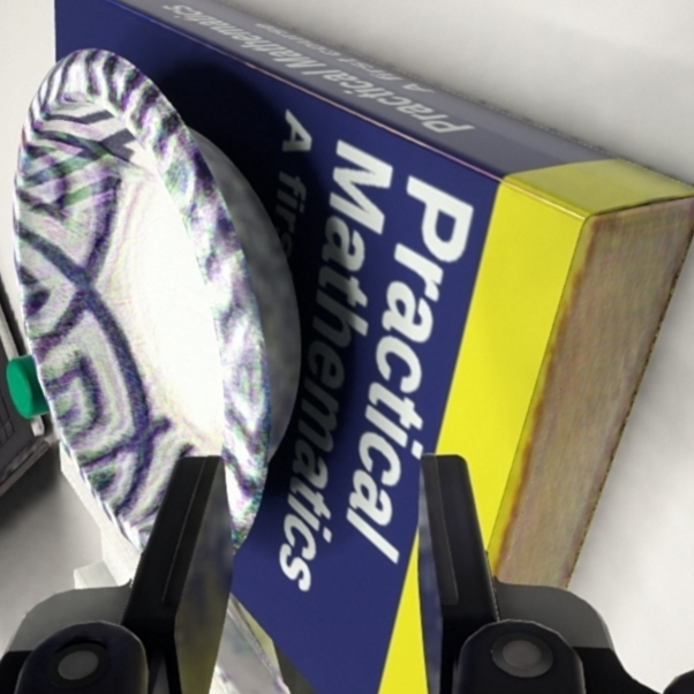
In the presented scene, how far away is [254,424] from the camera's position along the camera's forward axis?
8.18 inches

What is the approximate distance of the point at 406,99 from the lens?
0.221 meters

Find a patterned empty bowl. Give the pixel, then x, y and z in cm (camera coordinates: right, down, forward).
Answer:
(113, 251), at (-8.2, -3.3, 30.9)

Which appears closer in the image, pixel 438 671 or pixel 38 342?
pixel 438 671

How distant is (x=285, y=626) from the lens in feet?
0.949

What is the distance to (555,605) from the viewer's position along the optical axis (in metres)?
0.099

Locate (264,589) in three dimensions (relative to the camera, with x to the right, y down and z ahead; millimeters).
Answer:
(-28, 81, 295)

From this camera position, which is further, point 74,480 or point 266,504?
point 74,480

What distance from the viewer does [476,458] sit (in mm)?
202

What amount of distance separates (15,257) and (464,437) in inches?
7.14

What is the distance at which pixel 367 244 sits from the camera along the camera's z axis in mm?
215

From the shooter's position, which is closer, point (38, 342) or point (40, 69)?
point (38, 342)

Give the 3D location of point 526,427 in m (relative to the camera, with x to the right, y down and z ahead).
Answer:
(0.039, 0.017, 0.190)

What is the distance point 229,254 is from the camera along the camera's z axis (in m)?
0.199

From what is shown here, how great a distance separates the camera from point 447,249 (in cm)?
19.4

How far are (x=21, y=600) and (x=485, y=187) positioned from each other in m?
0.658

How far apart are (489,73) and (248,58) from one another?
0.214 ft

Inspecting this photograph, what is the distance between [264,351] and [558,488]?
0.080 meters
